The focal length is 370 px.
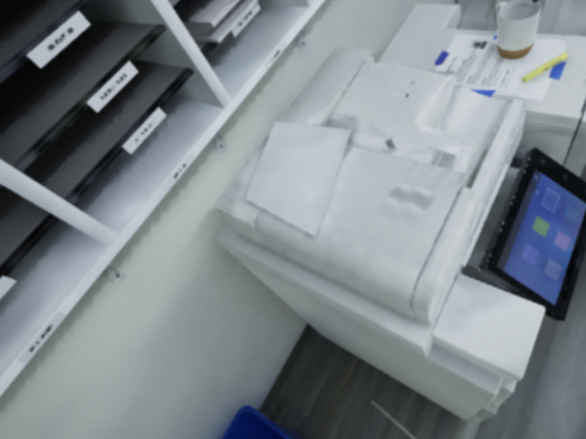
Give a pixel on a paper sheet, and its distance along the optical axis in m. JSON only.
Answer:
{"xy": [288, 185], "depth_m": 0.756}

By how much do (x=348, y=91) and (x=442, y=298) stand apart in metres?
0.500

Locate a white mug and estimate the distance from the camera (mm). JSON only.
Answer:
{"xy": [523, 16], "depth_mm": 866}

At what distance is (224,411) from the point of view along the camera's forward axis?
1396 mm

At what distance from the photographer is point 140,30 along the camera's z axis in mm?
448

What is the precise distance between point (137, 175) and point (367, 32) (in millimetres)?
1136

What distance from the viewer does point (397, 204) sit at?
64.7 cm

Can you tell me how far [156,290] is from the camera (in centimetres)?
95.9

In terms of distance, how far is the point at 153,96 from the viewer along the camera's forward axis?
48.5 cm

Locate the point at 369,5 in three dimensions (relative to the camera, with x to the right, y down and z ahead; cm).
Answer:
(27.5, -77.5, 127.6)

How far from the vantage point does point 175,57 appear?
0.487 metres

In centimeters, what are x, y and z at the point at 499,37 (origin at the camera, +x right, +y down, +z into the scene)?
(51.7, -45.7, 87.4)

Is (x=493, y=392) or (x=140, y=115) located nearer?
(x=140, y=115)

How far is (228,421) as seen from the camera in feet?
4.746

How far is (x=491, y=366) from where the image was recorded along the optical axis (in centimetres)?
61.3

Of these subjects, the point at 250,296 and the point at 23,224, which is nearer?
the point at 23,224

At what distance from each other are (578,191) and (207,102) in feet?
2.347

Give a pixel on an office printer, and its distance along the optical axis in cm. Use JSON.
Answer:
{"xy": [445, 180], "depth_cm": 63.7}

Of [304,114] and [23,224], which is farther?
[304,114]

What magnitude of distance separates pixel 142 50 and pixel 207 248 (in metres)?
0.687
